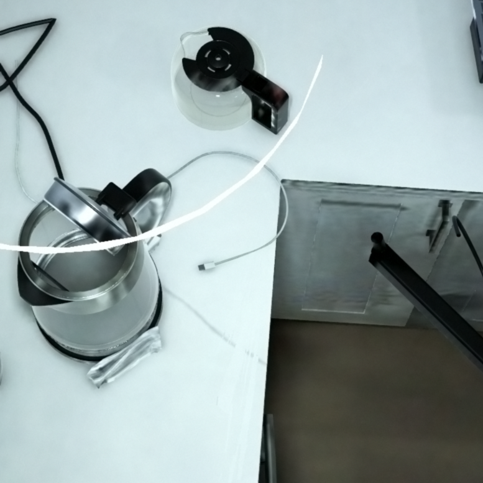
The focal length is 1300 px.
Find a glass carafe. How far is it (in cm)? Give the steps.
Position in the image: (225, 91)
Edge pixels: (227, 130), (233, 27)
Size in the image = sqrt((233 - 227)**2 + (130 - 27)**2) = 103 px
Physical size ~ 13.8 cm
Distance from the camera = focal length * physical size / size in the image = 1300 * 13.8 / 103 = 174.2 cm
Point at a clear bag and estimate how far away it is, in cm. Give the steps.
Position in the image: (105, 372)
Edge pixels: (91, 381), (160, 336)
Size in the image = sqrt((160 - 91)**2 + (381 - 336)**2) = 82 px
Physical size ~ 10.0 cm
Distance from the camera = focal length * physical size / size in the image = 1300 * 10.0 / 82 = 158.5 cm
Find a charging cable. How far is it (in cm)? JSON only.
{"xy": [212, 266], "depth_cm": 167.0}
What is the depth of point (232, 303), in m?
1.660
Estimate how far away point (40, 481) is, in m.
1.564
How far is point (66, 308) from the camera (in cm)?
142.3
